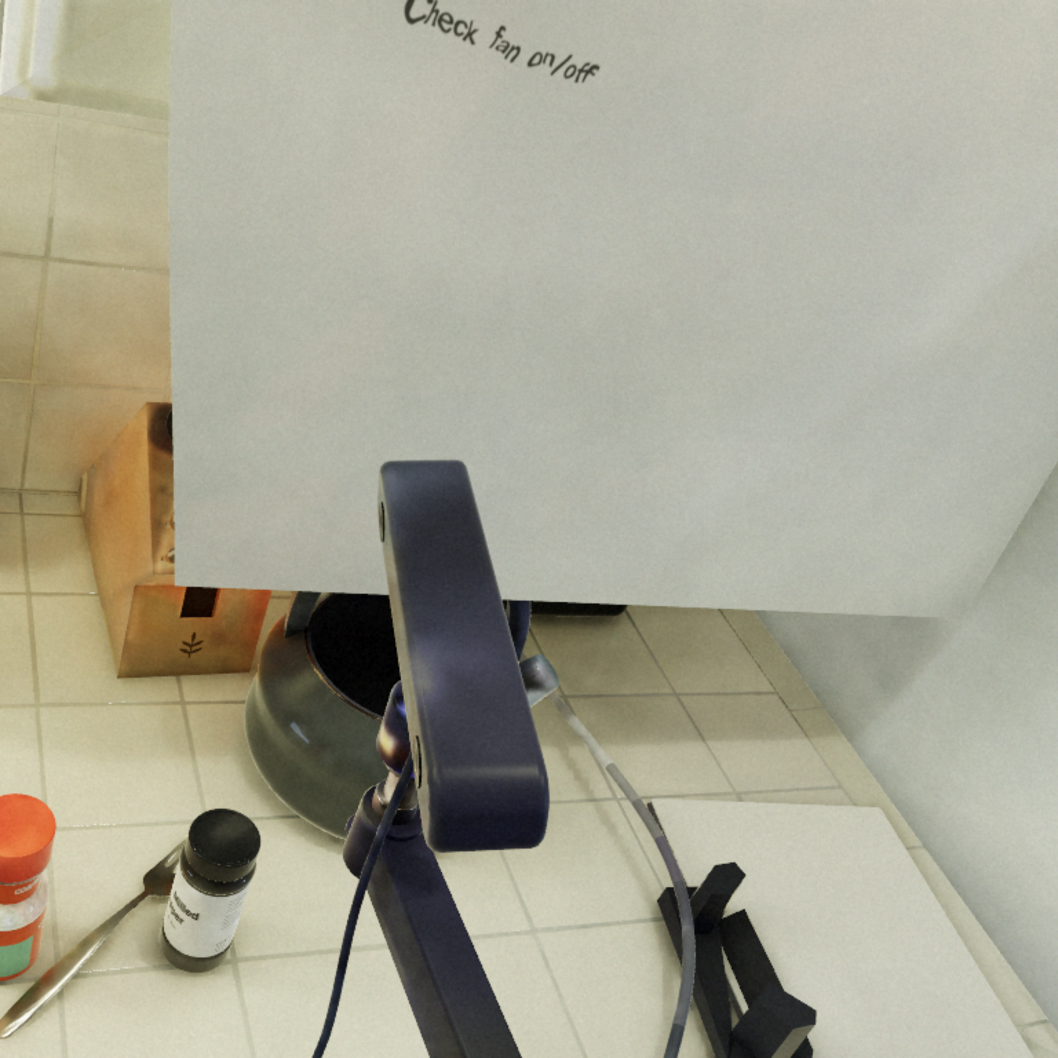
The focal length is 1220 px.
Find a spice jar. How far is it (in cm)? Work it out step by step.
Position in the image: (201, 907)
Edges: (168, 901), (238, 922)
Apparent span = sqrt((238 - 168)^2 + (922 - 901)^2) = 73 px
Actual span: about 4.3 cm
Distance = focal length * actual span / apparent span = 1220 * 4.3 / 73 = 71.9 cm
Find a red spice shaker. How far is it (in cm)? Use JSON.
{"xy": [15, 911], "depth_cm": 67.2}
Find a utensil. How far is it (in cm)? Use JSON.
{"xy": [55, 976], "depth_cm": 70.9}
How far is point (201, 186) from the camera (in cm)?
58.0
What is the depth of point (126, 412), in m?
1.039
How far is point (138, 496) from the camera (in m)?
0.852
